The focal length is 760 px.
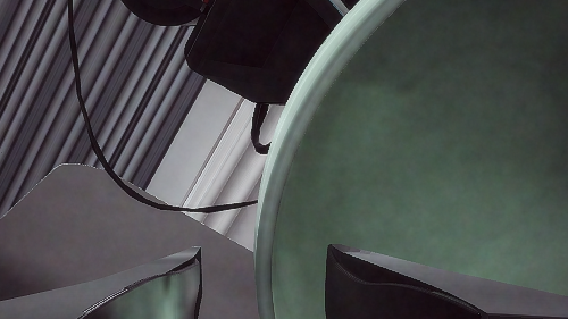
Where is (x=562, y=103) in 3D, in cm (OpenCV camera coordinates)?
(7.2, -1.4, 20.0)

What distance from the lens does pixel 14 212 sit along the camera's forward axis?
1.847ft

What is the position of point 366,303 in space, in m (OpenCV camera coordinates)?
(0.012, 0.021, 0.113)

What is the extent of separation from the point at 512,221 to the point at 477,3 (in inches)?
2.48

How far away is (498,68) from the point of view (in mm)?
193

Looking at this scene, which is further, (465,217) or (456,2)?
(465,217)

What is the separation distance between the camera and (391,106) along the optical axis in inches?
7.45

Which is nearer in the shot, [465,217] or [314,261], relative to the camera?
[314,261]

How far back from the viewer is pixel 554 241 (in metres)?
0.211

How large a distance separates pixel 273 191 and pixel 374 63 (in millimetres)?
57

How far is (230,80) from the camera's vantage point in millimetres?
240

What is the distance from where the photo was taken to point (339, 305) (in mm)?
129

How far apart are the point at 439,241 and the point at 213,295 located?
0.435 m

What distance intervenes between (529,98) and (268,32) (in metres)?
0.090

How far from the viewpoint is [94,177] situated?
0.700 meters

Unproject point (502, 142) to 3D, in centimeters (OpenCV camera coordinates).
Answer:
(5.7, -0.4, 20.0)

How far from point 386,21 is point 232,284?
0.513m

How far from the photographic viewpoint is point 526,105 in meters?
0.198

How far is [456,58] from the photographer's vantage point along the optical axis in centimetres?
18.9

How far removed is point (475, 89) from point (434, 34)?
0.067 feet
